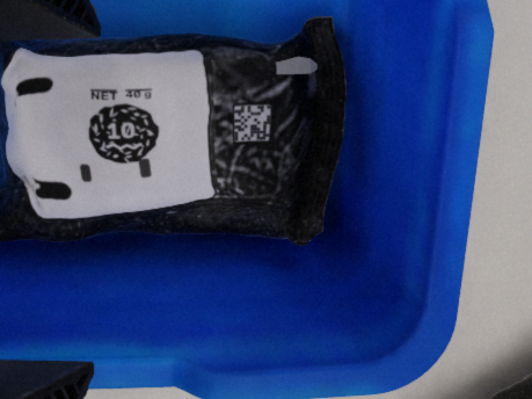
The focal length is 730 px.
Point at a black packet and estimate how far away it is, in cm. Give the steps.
Position in the image: (100, 171)
Endpoints: (141, 35), (141, 231)
Apparent size = 231 - 35 = 196 px
True size: about 6.8 cm
Depth = focal length * true size / apparent size = 730 * 6.8 / 196 = 25.3 cm
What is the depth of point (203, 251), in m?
0.275
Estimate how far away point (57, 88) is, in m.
0.231
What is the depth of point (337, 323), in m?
0.240
